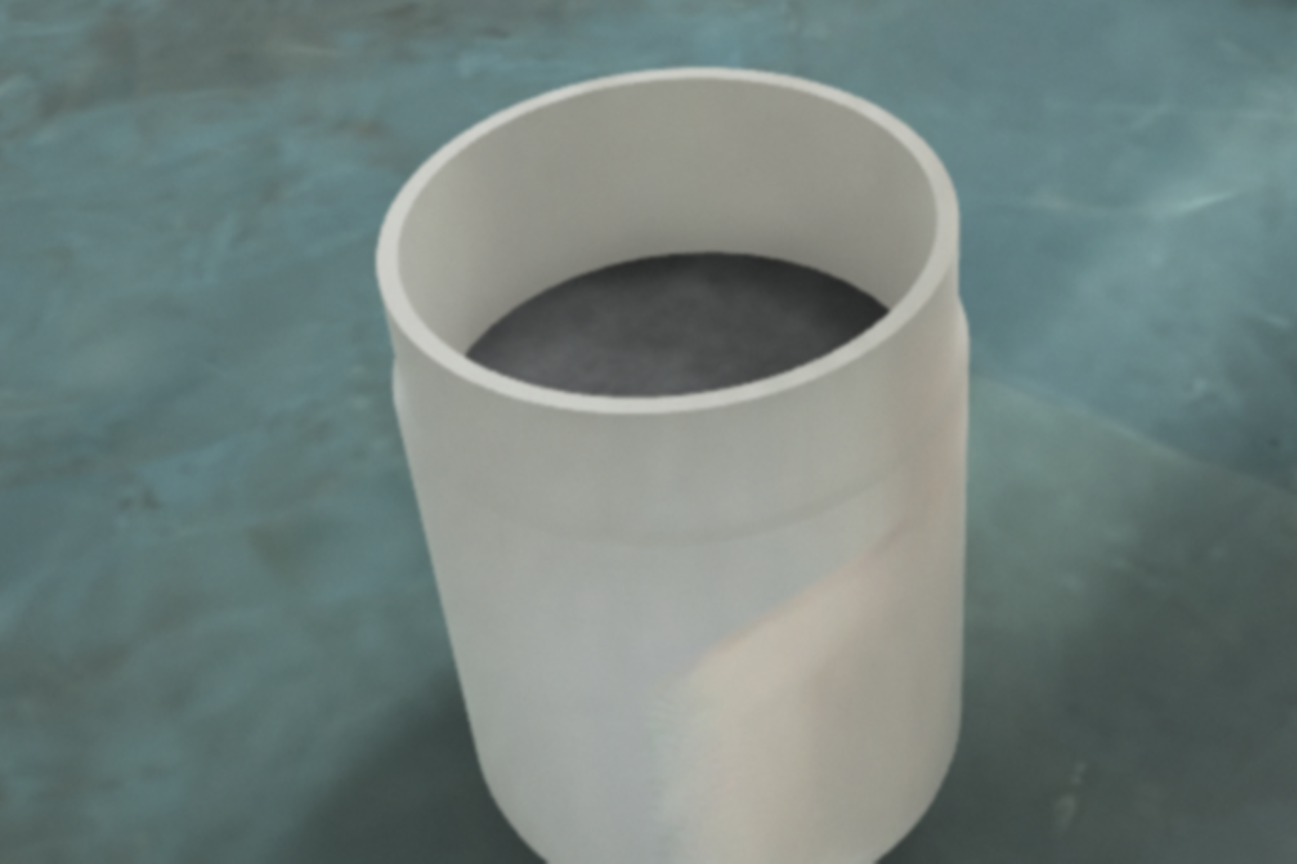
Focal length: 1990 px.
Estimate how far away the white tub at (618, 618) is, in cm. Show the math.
True size ≈ 5.1 cm
Edges: (408, 465), (965, 465)
Size in pixels = 965 - 408 = 557 px
Distance from the camera = focal length * true size / size in pixels = 1990 * 5.1 / 557 = 18.2 cm
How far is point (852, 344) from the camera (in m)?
0.165
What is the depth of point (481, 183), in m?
0.198
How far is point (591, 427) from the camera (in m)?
0.163
